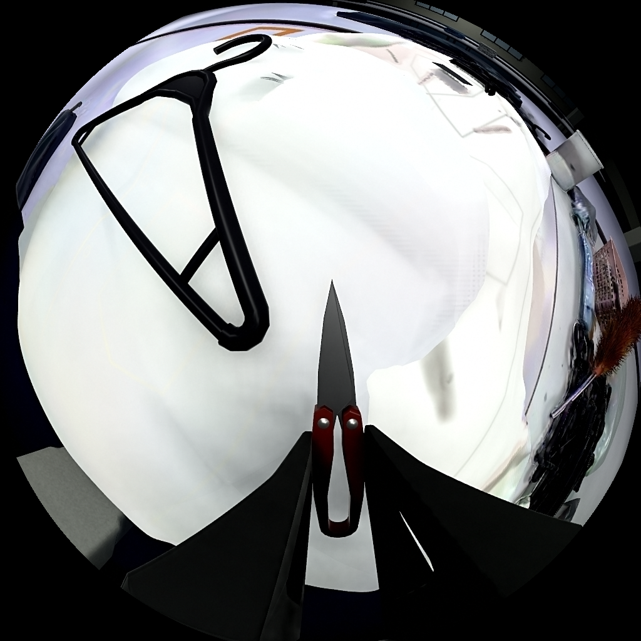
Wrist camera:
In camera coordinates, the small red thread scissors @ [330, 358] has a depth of 77 mm.
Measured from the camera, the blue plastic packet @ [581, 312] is 293 mm away.
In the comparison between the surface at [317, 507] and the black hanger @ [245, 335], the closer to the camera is the surface at [317, 507].
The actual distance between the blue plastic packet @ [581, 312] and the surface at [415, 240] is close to 601 mm.
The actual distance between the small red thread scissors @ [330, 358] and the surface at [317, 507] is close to 65 mm.
